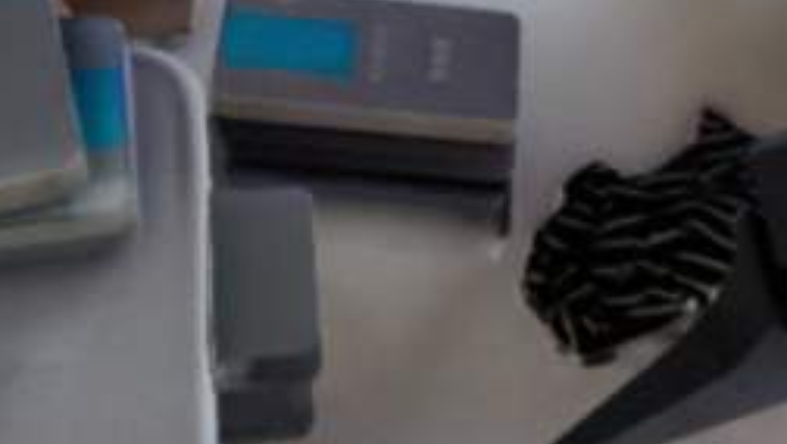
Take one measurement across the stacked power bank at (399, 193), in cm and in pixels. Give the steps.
Physical span ≈ 14.0 cm
Opposite edges: (224, 173), (502, 205)
Span in pixels = √((502 − 224)² + (205 − 173)²) = 280 px
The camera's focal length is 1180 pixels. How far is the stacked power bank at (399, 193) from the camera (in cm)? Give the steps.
Depth = focal length × physical span / span in pixels = 1180 × 14.0 / 280 = 59.0 cm
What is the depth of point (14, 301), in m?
0.329
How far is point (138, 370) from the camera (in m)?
0.326
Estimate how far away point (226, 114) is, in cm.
53.7
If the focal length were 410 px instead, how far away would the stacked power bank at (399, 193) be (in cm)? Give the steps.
Depth = focal length × physical span / span in pixels = 410 × 14.0 / 280 = 20.5 cm
